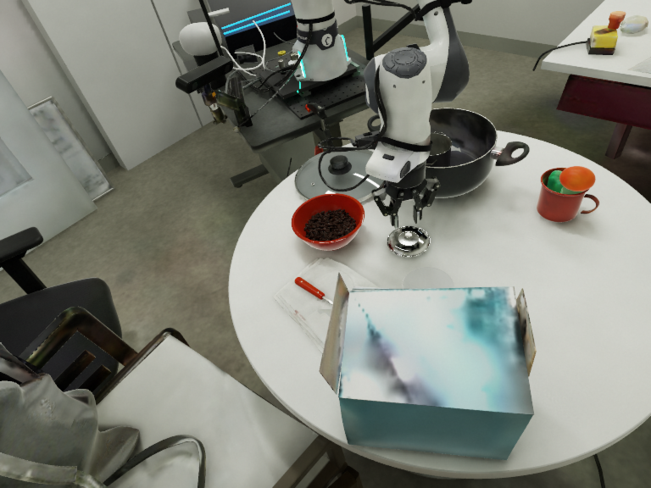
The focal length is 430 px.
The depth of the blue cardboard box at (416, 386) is 535 mm.
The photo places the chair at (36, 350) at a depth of 826 mm.
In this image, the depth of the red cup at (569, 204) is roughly 863 mm.
